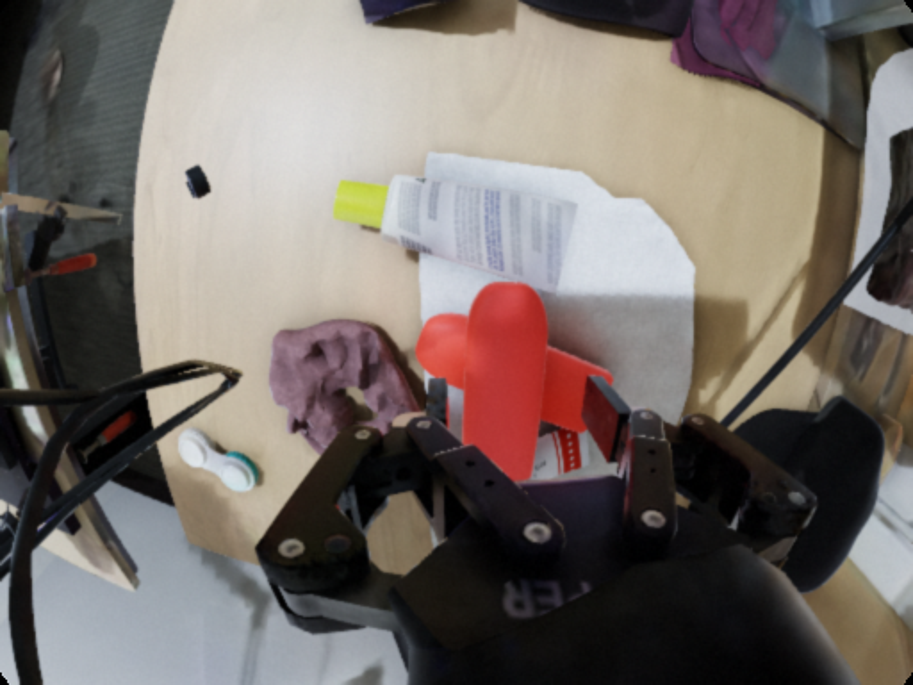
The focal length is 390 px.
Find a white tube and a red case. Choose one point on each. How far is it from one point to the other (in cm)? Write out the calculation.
White tube: pixel (505, 234), depth: about 18.9 cm
Red case: pixel (498, 311), depth: about 17.1 cm
Difference across the image: about 4.1 cm
Depth difference = 18.9 - 17.1 = 1.8 cm
Distance = sqrt(difference across the image^2 + depth difference^2) = sqrt(4.1^2 + 1.8^2) = 4.5 cm
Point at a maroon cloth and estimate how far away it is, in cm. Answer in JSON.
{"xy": [749, 16], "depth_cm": 14.1}
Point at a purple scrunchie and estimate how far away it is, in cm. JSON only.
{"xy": [300, 357], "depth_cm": 19.7}
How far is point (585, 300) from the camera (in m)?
0.215
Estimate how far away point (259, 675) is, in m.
0.642
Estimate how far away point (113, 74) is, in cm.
71.4
